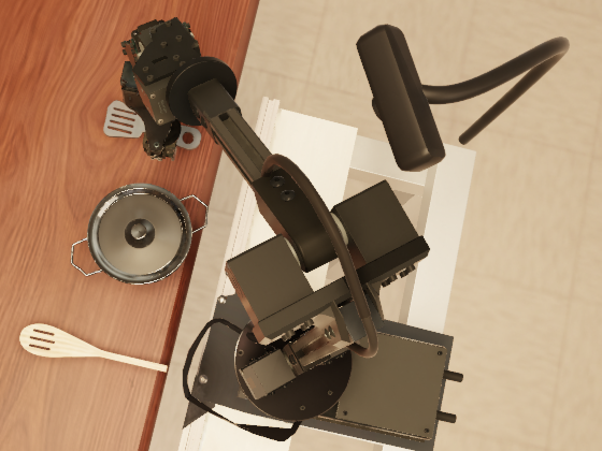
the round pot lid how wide 9.9 centimetres
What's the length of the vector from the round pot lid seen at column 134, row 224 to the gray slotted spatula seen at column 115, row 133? 11.9 centimetres
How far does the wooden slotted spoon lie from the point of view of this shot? 79.1 centimetres
